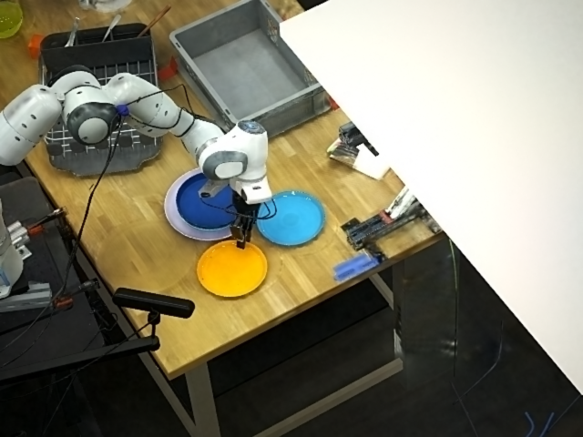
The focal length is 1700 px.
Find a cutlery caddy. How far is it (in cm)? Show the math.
Location: (81, 50)
Edges: (41, 54), (151, 39)
Apparent size = √((151 − 41)² + (54 − 39)²) = 111 px
Physical size ≈ 30.0 cm
Depth = focal length × physical size / apparent size = 1700 × 30.0 / 111 = 459.5 cm
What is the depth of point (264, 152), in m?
4.128
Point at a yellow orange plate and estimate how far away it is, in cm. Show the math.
Location: (230, 270)
Edges: (196, 268), (266, 268)
Apparent size = 266 − 196 = 70 px
Physical size ≈ 17.8 cm
Depth = focal length × physical size / apparent size = 1700 × 17.8 / 70 = 432.3 cm
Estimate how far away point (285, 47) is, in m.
4.673
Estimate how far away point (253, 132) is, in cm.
408.9
